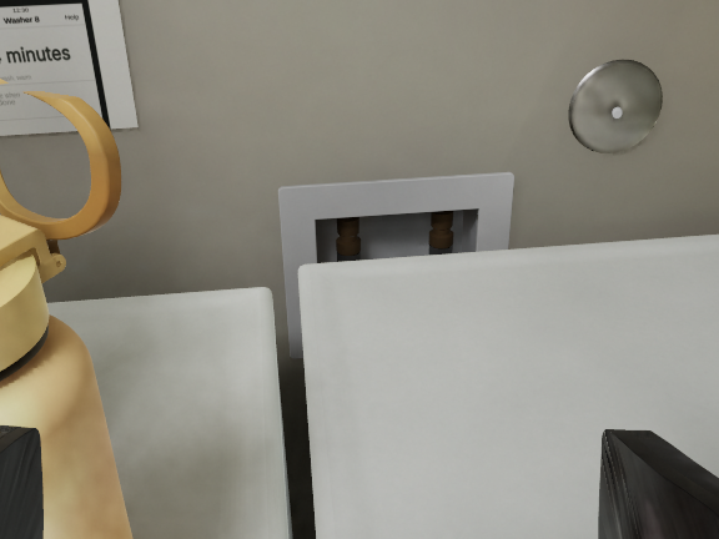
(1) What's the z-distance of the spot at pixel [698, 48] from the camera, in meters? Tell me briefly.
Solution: The spot at pixel [698, 48] lies at roughly 0.836 m from the camera.
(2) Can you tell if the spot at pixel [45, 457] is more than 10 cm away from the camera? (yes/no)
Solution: Yes.
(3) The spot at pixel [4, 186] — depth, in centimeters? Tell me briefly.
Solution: The spot at pixel [4, 186] has a depth from the camera of 27.2 cm.
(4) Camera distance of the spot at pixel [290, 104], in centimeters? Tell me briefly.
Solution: From where the picture was taken, the spot at pixel [290, 104] is about 80.0 cm away.
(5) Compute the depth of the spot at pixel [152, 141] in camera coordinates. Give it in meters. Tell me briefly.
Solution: From the lens, the spot at pixel [152, 141] is about 0.798 m away.
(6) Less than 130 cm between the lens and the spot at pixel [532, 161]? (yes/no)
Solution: Yes.
